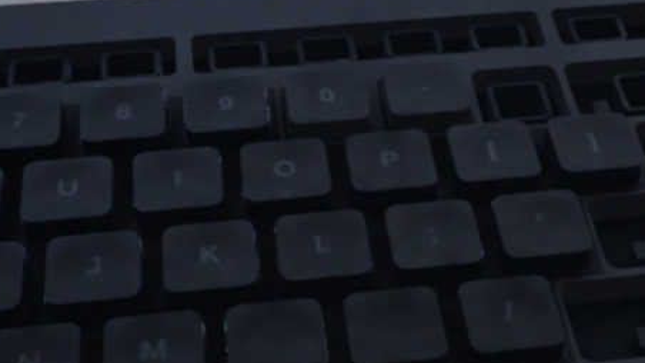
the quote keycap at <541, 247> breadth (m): 0.017
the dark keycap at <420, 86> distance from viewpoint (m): 0.254
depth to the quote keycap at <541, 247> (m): 0.224
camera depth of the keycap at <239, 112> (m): 0.246
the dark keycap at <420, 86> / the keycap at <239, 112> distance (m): 0.035
